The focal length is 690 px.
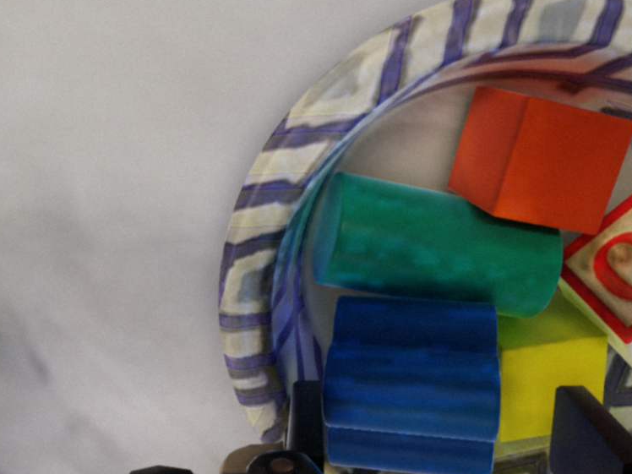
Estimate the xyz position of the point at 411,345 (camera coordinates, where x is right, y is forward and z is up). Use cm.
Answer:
(2.3, 16.8, -2.7)

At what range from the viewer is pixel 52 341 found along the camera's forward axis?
0.656 feet

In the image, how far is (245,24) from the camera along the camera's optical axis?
17.9 centimetres

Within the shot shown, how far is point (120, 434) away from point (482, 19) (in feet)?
0.519

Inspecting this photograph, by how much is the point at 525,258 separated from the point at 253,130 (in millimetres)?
79

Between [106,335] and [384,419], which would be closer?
[384,419]

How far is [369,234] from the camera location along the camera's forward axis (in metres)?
0.167

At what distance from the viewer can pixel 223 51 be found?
18.0 centimetres

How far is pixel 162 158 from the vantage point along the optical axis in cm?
18.7

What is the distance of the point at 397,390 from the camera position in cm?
15.7

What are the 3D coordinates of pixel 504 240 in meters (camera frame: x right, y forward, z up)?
(0.048, 0.175, -0.001)

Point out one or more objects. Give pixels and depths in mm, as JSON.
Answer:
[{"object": "red block", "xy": [574, 162], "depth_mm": 165}, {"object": "blue block", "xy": [390, 356], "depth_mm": 162}]

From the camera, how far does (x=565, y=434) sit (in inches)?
6.03

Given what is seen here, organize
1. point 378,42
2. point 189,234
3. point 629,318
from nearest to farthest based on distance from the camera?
1. point 378,42
2. point 629,318
3. point 189,234

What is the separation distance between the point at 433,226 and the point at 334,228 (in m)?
0.025

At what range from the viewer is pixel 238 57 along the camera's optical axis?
181 millimetres

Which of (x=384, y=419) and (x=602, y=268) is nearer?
(x=384, y=419)

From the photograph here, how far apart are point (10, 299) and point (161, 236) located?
0.046 m
